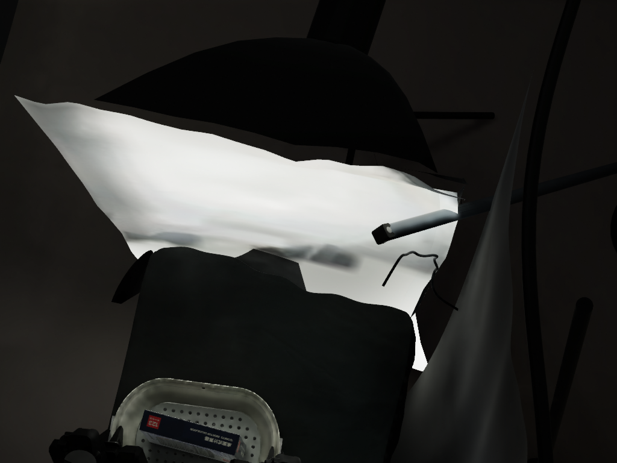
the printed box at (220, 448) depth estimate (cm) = 388
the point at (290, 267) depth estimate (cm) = 418
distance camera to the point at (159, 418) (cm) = 390
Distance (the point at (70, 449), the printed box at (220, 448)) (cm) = 27
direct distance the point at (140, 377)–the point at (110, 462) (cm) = 21
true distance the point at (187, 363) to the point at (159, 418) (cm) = 20
